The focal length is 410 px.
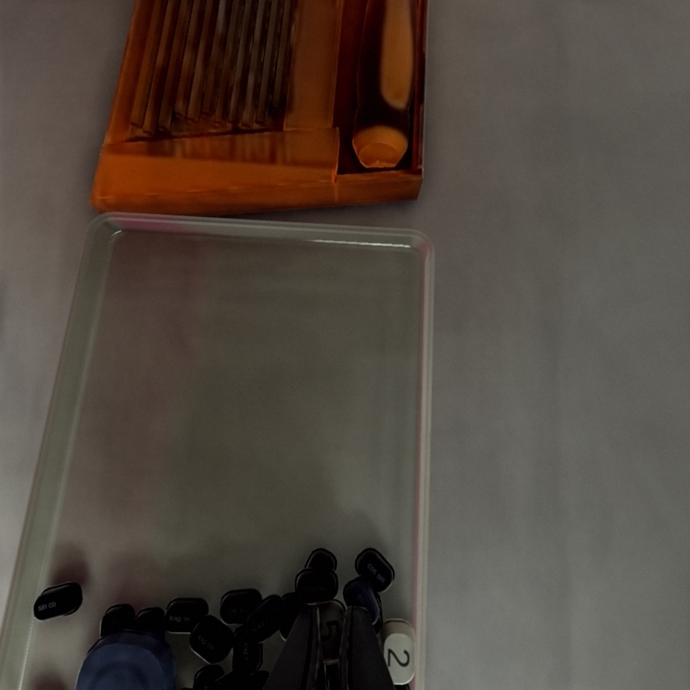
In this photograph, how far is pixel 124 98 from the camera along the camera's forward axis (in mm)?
112

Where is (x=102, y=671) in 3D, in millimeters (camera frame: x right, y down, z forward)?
(-49, 66, 83)

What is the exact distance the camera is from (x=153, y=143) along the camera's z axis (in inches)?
4.19

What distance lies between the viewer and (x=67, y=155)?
4.72 inches

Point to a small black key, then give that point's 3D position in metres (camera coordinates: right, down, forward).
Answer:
(246, 598), at (-0.022, 0.055, 0.089)

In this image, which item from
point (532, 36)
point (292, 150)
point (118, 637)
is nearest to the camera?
point (118, 637)

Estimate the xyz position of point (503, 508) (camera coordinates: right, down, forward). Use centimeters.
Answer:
(3.8, 4.0, 9.9)

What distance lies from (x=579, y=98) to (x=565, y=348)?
0.254 feet

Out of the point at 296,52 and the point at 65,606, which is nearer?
the point at 65,606

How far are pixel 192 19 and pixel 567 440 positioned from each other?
0.155 metres

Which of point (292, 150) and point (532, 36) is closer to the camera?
point (292, 150)

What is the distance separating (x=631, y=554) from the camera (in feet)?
0.316

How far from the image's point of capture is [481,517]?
9.8 centimetres

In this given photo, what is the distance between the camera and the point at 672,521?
98 mm

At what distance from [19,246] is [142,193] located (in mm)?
42

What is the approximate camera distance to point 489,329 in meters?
0.108

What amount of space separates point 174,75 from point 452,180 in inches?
3.31

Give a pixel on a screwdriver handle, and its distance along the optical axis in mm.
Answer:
[385, 54], 106 mm

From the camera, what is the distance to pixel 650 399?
0.104 meters
